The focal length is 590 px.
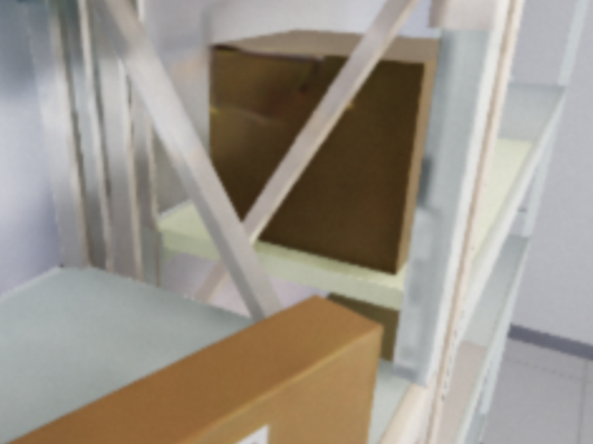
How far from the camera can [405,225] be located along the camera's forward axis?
0.630 metres

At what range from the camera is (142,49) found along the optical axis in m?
0.509

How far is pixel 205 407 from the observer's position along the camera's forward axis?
26.0cm

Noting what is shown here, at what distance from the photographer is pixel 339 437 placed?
0.336 meters

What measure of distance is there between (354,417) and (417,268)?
13.6 centimetres

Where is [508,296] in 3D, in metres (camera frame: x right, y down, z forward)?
(0.547, 0.201, 1.588)

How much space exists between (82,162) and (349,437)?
1.405ft

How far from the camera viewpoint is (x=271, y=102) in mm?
644

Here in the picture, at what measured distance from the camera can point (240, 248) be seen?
531mm

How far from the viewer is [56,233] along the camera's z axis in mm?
637

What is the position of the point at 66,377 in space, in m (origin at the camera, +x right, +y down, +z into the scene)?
(-0.183, 0.124, 0.451)

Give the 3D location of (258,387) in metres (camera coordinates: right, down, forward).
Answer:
(-0.019, 0.079, 0.276)

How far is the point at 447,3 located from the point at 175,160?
0.833ft

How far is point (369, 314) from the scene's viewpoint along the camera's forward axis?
4.219 feet

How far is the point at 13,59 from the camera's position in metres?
0.549
